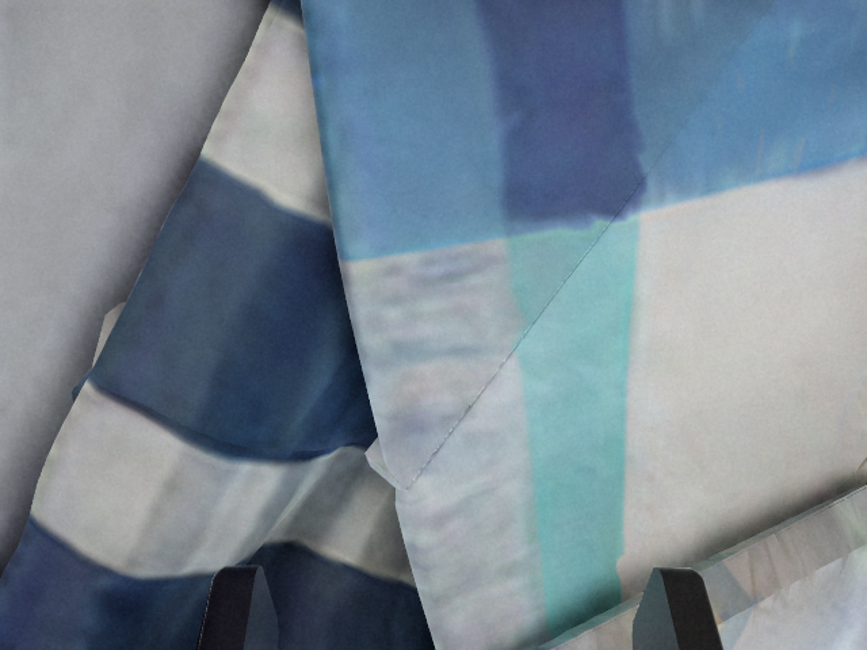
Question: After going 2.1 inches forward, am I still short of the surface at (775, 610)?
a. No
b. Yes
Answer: a. No

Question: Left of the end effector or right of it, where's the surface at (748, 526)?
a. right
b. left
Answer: a. right

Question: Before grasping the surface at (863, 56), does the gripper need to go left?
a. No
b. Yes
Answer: a. No

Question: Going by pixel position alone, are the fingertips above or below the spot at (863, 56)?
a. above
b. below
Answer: b. below

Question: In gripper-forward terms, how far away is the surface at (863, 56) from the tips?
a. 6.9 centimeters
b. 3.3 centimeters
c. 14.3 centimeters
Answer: a. 6.9 centimeters

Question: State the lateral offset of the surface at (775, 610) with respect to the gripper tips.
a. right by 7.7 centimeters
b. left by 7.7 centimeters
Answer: a. right by 7.7 centimeters

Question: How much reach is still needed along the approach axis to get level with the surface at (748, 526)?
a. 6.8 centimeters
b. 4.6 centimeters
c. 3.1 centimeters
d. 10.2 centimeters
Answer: b. 4.6 centimeters

